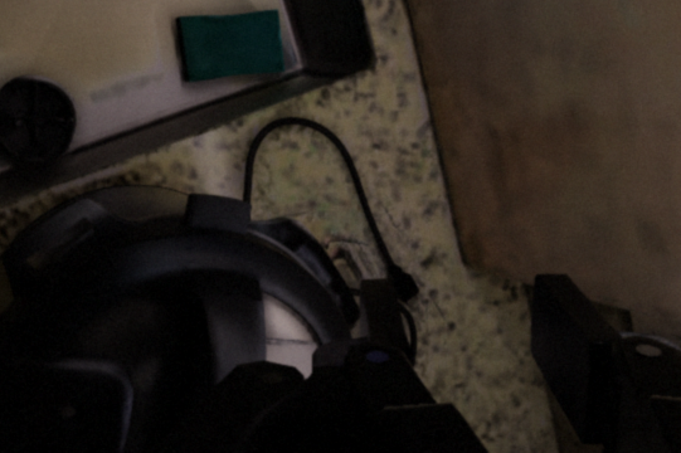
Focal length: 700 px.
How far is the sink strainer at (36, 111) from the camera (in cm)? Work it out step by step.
Actual size ≈ 8.3 cm
Edges: (36, 75), (36, 162)
Apparent size = 162 - 75 = 87 px
Distance from the camera = focal length · actual size / apparent size = 700 · 8.3 / 87 = 66.8 cm
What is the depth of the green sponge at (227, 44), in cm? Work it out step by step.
Actual size ≈ 11.5 cm
Edges: (180, 49), (281, 39)
Apparent size = √((281 - 180)² + (49 - 39)²) = 101 px
Distance from the camera = focal length · actual size / apparent size = 700 · 11.5 / 101 = 79.7 cm
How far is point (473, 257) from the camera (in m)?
0.755
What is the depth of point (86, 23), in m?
0.712
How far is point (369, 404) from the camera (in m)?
0.109
